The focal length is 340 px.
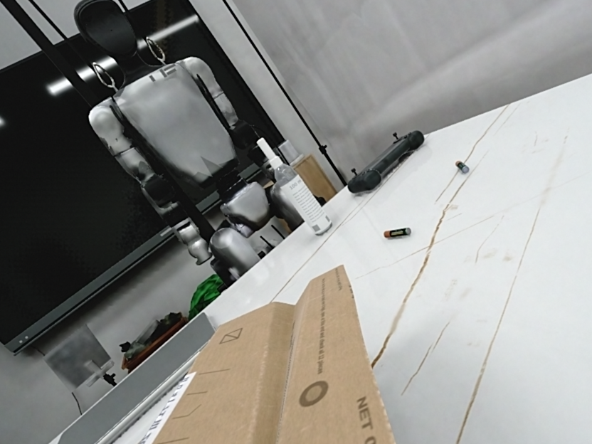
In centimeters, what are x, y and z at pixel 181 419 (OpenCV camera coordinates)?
(-5.1, 8.8, 15.1)

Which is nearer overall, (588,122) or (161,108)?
(588,122)

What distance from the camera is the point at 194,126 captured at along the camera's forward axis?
90.8 centimetres

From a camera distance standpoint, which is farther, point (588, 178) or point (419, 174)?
point (419, 174)

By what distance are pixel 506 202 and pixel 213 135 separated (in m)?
0.754

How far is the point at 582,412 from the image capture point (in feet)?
0.521

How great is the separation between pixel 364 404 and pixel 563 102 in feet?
1.981

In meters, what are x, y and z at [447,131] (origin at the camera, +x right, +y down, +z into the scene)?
(0.344, -0.204, 0.758)

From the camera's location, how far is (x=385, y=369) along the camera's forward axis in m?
0.271

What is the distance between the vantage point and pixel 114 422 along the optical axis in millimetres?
498

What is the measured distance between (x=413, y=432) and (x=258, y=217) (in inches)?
31.89

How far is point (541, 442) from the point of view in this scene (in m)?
0.160

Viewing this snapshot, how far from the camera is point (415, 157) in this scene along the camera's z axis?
0.738 meters

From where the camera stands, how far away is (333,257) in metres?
0.550

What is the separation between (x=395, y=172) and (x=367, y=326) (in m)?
0.480

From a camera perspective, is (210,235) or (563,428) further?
(210,235)

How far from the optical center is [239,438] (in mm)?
123
